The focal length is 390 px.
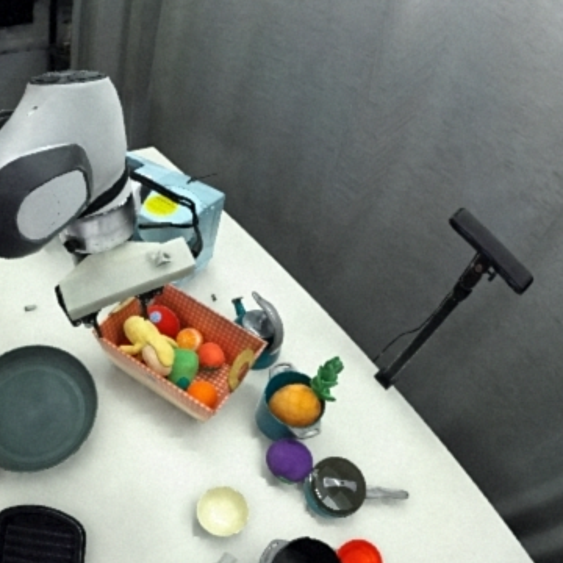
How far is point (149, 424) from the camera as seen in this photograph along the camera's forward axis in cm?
62.0

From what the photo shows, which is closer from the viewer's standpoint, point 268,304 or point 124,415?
point 124,415

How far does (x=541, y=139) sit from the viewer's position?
32.05 inches

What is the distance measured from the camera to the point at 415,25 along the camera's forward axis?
3.029 feet

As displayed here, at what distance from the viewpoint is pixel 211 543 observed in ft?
1.655

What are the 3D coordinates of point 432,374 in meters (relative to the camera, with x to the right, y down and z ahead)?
(0.543, 0.311, 1.299)

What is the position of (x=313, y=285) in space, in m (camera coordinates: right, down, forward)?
(0.130, 0.015, 1.598)

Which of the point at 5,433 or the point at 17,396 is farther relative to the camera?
the point at 17,396

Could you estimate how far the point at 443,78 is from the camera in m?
0.939

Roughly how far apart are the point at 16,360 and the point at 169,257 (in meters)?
0.477

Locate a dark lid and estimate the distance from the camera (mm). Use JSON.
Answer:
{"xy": [332, 485], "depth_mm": 591}

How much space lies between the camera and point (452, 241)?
110.6 cm

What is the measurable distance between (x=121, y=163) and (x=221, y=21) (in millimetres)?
1396

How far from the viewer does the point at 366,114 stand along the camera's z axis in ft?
3.803

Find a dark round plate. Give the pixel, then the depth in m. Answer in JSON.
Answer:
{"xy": [50, 388], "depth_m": 0.599}

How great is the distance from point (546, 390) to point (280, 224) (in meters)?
1.161

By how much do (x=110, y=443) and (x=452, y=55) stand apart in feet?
3.987

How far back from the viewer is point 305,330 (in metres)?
0.882

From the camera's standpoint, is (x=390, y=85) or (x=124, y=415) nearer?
(x=124, y=415)
